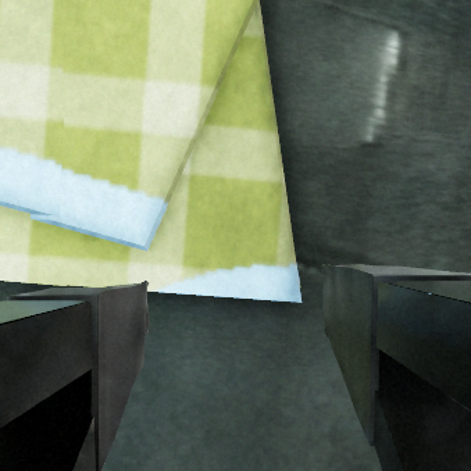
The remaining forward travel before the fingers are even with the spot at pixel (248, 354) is 6.3 centimetres.
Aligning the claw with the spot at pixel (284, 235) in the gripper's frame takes 0.9 centimetres to the right and 2.2 centimetres down.
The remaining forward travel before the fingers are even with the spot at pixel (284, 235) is 7.1 centimetres.
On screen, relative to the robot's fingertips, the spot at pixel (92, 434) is lower.
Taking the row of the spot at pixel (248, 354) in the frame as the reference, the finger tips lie above it.
